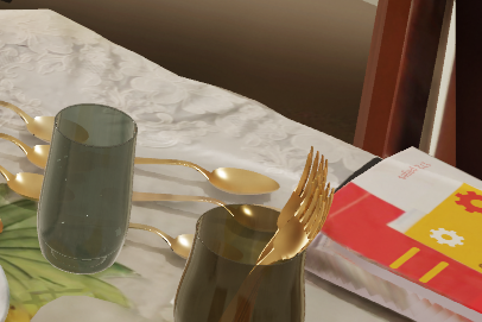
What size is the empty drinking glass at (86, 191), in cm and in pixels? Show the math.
Real span ~ 12.6 cm
Edge pixels: (76, 274), (97, 103)
Span in pixels = sqrt((97 - 76)**2 + (274 - 103)**2) = 172 px
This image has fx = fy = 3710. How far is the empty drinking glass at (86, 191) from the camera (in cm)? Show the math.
Distance = focal length * real span / span in pixels = 3710 * 12.6 / 172 = 271.8 cm
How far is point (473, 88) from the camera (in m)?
2.92
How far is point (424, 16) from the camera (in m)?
2.88
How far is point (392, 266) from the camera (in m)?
2.71
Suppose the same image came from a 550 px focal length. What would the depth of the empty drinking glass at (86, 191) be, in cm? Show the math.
Distance = focal length * real span / span in pixels = 550 * 12.6 / 172 = 40.3 cm
